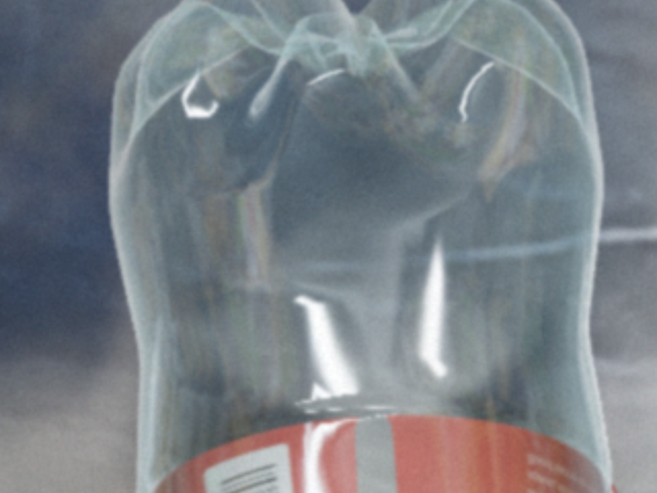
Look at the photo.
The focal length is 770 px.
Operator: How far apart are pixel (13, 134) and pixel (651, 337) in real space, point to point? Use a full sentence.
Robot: The vector from pixel (13, 134) to pixel (651, 337) has a length of 11.3 centimetres.
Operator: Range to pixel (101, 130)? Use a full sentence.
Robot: From the lens, pixel (101, 130) is about 12.1 centimetres away.
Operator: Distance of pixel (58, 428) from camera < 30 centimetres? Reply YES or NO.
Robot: YES.
